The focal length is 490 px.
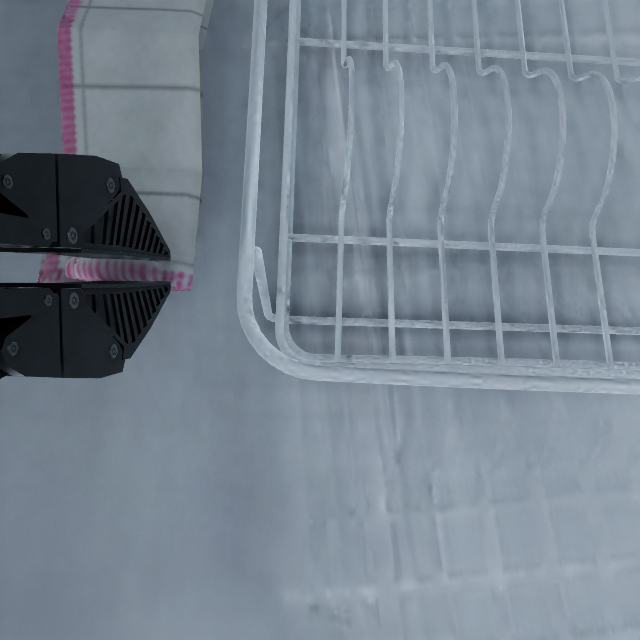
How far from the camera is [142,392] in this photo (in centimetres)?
25.2

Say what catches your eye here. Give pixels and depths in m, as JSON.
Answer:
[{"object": "wire dish rack", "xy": [428, 367], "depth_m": 0.211}]

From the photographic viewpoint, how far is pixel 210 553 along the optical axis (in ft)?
0.770

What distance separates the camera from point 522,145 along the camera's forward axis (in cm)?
30.5

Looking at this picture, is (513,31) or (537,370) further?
(513,31)

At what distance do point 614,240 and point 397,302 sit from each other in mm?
137

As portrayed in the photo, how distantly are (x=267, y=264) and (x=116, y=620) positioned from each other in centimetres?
18.6

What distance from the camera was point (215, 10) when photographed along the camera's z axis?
1.043ft

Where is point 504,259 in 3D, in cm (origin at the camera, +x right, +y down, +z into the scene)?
(10.6, -3.5, 28.4)

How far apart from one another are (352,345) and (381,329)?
0.72 inches

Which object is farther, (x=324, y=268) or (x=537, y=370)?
(x=324, y=268)

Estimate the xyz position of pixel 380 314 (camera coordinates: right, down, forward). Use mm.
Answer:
(33, -3, 271)

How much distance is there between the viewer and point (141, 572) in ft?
0.758

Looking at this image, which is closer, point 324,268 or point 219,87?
point 324,268

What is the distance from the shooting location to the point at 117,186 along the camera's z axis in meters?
0.160

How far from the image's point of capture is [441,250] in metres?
0.252

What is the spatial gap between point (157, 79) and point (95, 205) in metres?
0.107

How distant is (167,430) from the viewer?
24.8 centimetres
